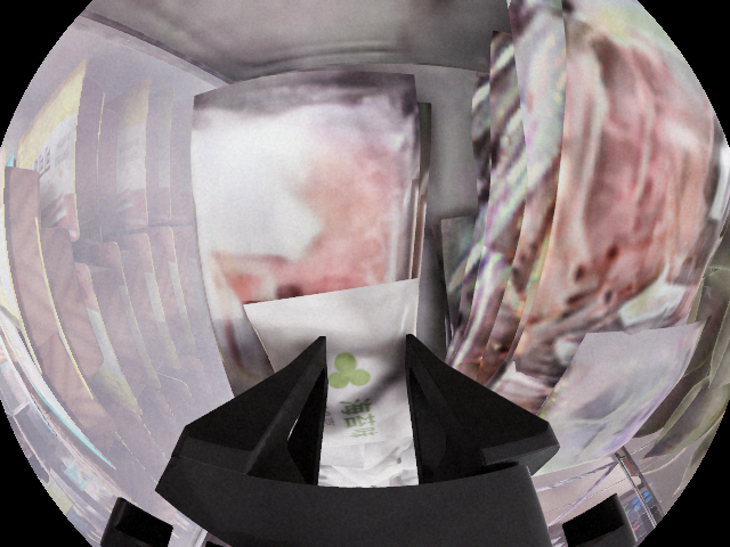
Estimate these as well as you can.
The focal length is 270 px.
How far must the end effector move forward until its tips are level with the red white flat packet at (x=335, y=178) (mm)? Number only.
18
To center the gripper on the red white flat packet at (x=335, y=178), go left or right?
left
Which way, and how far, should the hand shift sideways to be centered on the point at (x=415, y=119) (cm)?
right by 2.0
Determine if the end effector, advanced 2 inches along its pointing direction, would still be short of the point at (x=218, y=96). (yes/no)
no
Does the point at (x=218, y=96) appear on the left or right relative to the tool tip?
left
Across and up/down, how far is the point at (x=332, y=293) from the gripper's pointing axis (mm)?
left by 14, up by 23
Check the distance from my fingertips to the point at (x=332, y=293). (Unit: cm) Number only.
2.8
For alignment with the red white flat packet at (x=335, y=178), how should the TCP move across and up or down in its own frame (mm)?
left by 12, up by 69
